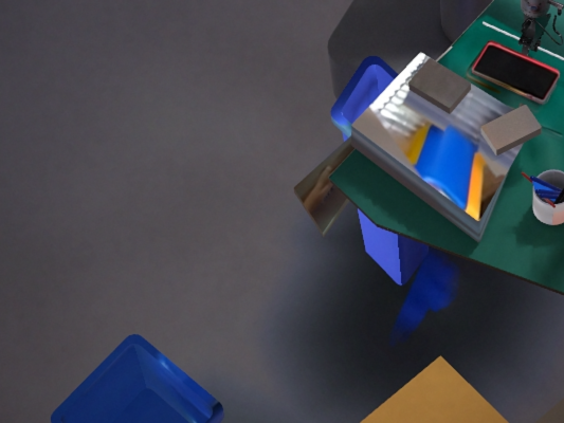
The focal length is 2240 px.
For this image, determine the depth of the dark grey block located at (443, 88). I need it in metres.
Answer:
approx. 4.35 metres
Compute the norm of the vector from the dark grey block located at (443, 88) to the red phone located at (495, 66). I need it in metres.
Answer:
approx. 0.18 metres
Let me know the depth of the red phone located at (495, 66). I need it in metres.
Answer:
approx. 4.48 metres
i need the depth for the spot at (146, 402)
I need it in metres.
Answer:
approx. 4.94 metres
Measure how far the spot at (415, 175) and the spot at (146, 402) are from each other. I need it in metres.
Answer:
approx. 0.98 metres
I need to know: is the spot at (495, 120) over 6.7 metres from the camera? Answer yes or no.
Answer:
no
